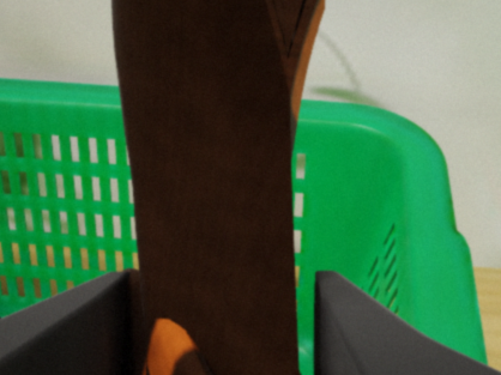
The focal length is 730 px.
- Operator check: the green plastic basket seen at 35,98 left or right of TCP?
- Left
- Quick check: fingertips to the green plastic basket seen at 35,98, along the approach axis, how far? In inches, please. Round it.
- About 8 inches
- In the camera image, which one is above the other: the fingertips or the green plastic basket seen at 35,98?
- The green plastic basket seen at 35,98
